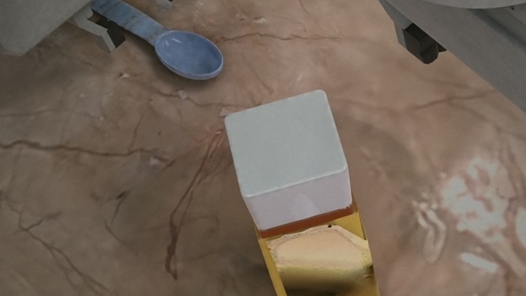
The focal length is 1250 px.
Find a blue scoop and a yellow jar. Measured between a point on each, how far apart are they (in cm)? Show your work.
Blue scoop: at (166, 41), depth ≈ 87.7 cm
Yellow jar: at (308, 254), depth ≈ 66.5 cm
Offset across the image ≈ 15.9 cm
Depth offset = 87.7 − 66.5 = 21.2 cm
Straight-line distance = √(offset across the image² + depth offset²) = √(15.9² + 21.2²) = 26.5 cm
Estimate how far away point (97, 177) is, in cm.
82.3
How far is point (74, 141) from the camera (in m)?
0.845
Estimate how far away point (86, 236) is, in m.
0.796
